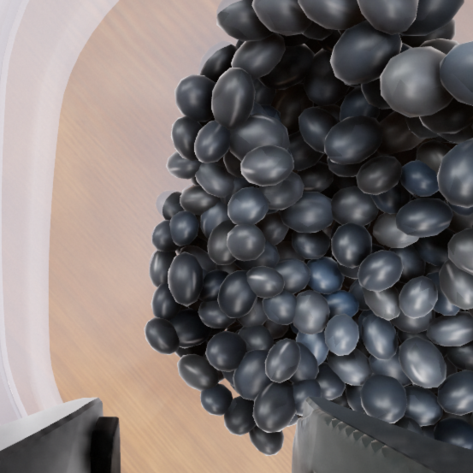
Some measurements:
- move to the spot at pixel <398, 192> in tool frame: 3.6 cm right, 4.2 cm up and 1.3 cm forward.
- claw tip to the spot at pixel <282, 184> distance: 4.8 cm.
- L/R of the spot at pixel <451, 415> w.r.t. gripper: Right.
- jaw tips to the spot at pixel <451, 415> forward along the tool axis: 1.3 cm.
